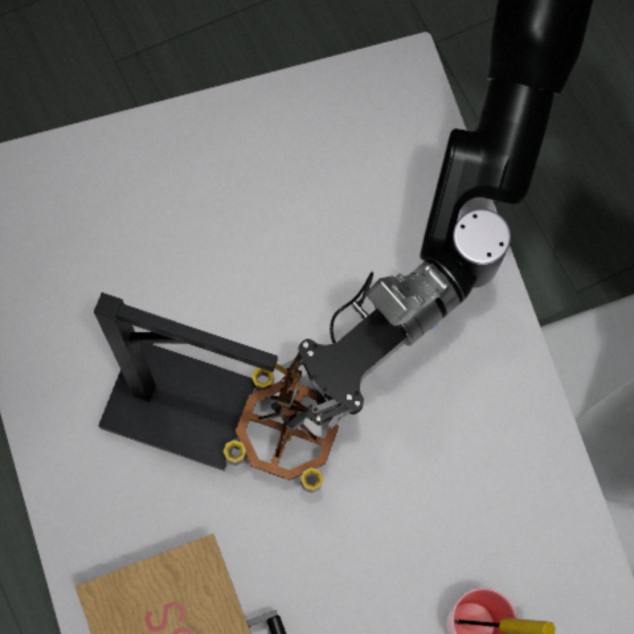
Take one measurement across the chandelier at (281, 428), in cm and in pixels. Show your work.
Real span ≈ 10.5 cm
Edges: (241, 414), (332, 447)
Span in the image = √((332 − 241)² + (447 − 414)²) = 97 px
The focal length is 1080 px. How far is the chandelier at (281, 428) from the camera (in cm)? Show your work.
Depth = focal length × real span ÷ span in the image = 1080 × 10.5 ÷ 97 = 116.9 cm
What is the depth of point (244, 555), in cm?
120.0
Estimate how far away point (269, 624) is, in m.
1.14
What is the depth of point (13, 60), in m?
2.15
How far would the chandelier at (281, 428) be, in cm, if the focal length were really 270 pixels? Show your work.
Depth = focal length × real span ÷ span in the image = 270 × 10.5 ÷ 97 = 29.2 cm
